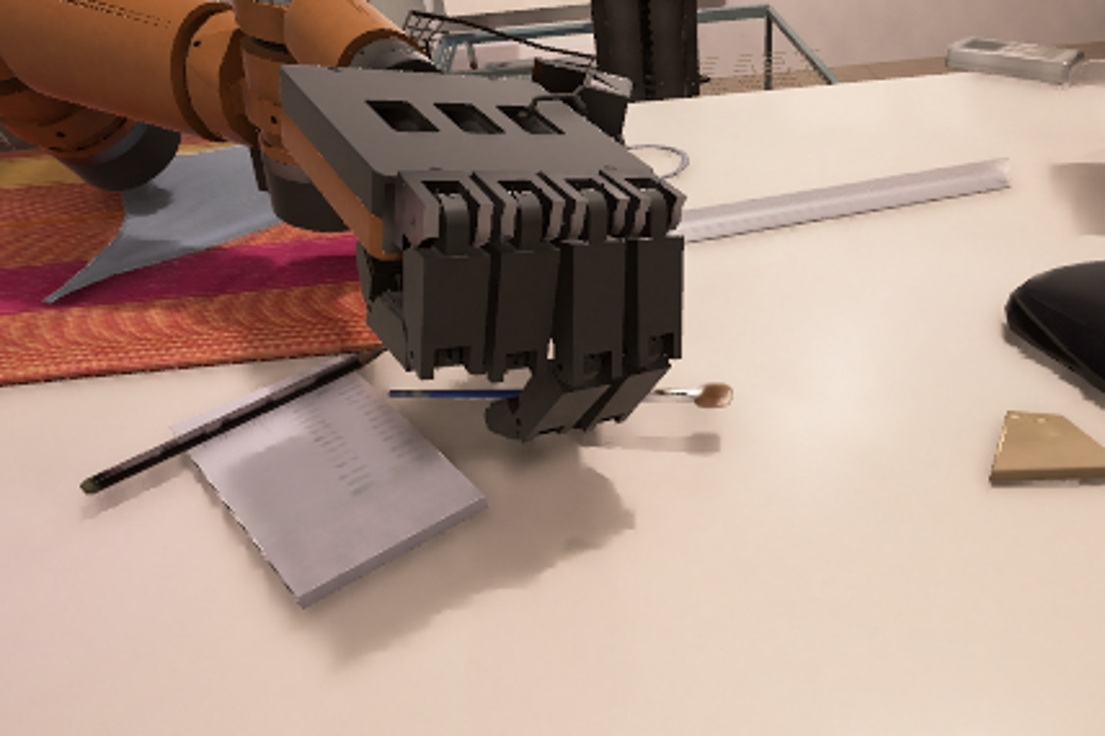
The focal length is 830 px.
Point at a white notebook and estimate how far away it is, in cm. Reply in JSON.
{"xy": [354, 471], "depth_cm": 43.4}
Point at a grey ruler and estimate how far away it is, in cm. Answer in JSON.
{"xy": [984, 179], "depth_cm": 65.6}
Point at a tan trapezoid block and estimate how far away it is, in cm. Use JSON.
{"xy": [1041, 458], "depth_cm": 40.6}
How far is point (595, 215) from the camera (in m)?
0.323
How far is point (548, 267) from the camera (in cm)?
32.0
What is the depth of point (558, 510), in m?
0.415
